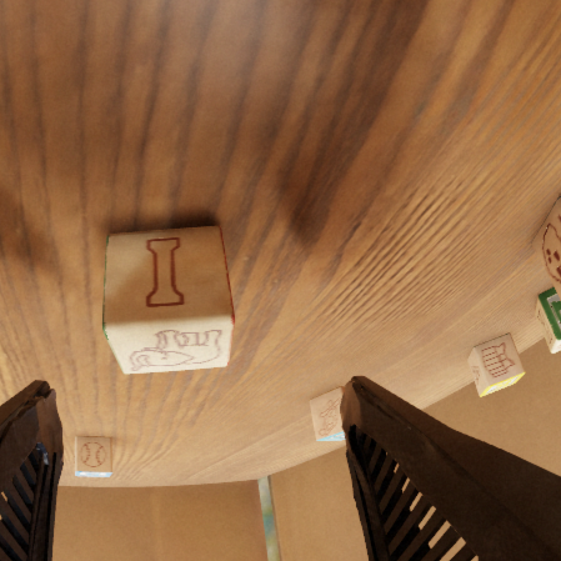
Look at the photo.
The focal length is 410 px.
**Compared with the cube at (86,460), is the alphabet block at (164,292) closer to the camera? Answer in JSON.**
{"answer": true}

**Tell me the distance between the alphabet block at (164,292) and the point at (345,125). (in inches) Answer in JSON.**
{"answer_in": 2.3}

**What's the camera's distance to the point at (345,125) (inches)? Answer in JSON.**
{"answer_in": 3.5}

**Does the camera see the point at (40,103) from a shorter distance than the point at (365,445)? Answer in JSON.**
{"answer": true}

